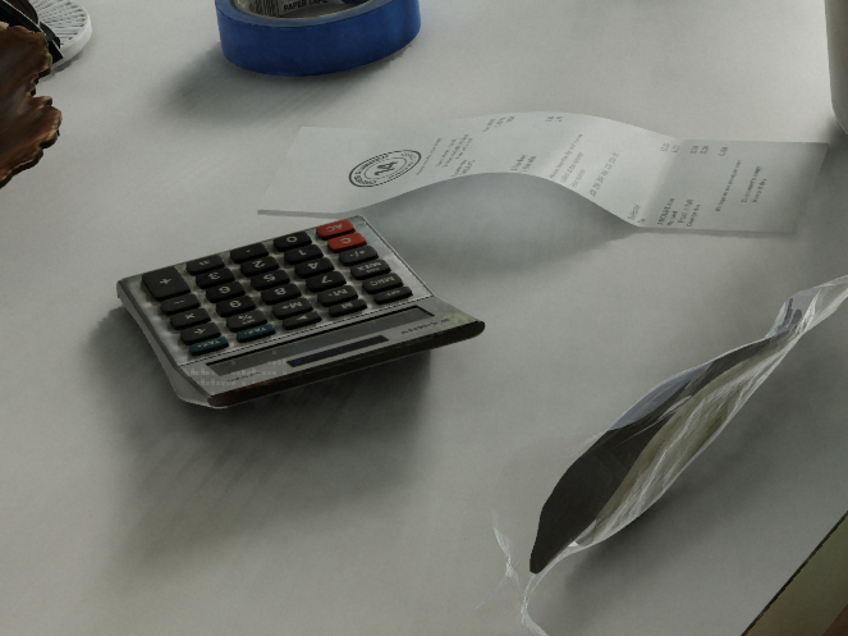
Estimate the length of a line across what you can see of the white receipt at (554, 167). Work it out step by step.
Real span ≈ 22.7 cm
Opposite edges: (286, 155), (816, 179)
Span in the image = √((816 - 286)² + (179 - 155)²) = 531 px
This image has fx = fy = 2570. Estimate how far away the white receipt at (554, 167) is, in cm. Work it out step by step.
Distance = focal length × real span / span in the image = 2570 × 22.7 / 531 = 109.9 cm
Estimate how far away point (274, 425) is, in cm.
91.0
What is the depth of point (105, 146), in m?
1.137
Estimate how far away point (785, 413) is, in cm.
87.4
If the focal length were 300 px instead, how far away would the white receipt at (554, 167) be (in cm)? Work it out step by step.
Distance = focal length × real span / span in the image = 300 × 22.7 / 531 = 12.8 cm
